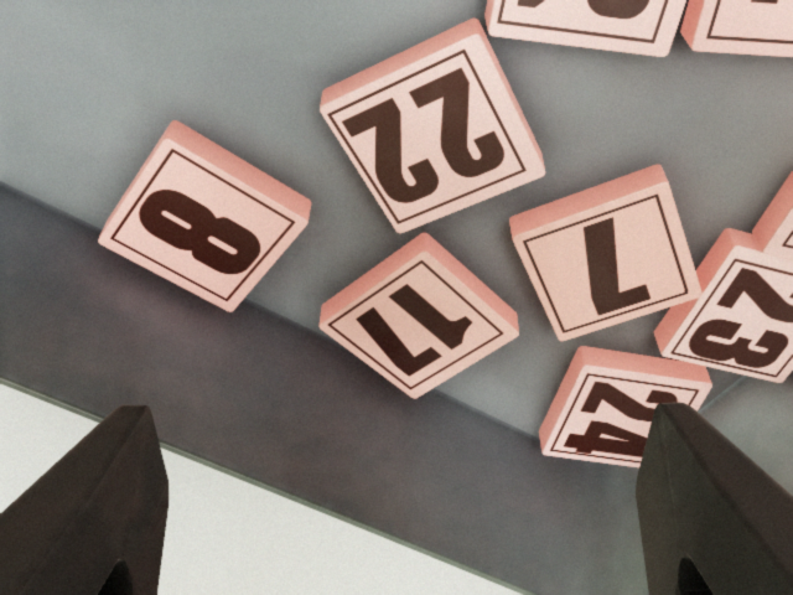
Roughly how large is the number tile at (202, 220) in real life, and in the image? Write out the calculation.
Physical span: about 3.0 cm
Edge pixels: (134, 179), (273, 263)
Apparent span = sqrt((273 - 134)^2 + (263 - 179)^2) = 162 px
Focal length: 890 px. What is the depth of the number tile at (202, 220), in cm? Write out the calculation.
Depth = focal length * physical span / apparent span = 890 * 3.0 / 162 = 16.5 cm
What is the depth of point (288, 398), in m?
0.18
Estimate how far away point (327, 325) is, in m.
0.18
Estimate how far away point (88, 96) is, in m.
0.16
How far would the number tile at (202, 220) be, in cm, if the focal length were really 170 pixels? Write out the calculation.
Depth = focal length * physical span / apparent span = 170 * 3.0 / 162 = 3.1 cm
